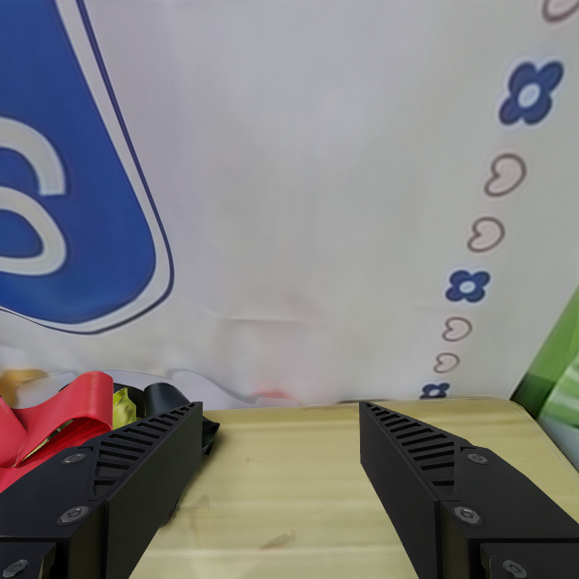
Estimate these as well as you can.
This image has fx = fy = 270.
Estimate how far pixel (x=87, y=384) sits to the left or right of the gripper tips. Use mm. 150 mm left
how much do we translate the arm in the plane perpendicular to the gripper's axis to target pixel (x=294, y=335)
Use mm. 9 mm right; 34 mm up
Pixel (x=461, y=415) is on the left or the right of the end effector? right
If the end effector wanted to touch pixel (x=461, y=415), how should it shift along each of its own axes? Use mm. 187 mm right; 54 mm down; 158 mm forward
